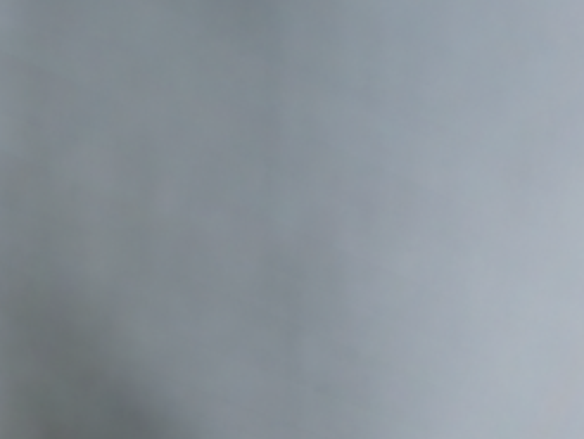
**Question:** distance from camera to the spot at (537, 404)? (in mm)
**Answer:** 134 millimeters

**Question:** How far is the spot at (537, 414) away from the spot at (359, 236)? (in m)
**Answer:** 0.033 meters

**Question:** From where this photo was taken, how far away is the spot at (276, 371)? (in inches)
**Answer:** 5.1 inches

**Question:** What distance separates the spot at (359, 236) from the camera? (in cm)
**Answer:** 12.7 centimeters

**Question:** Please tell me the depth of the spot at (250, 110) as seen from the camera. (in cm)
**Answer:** 12.2 centimeters

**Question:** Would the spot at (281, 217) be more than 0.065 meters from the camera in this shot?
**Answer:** yes

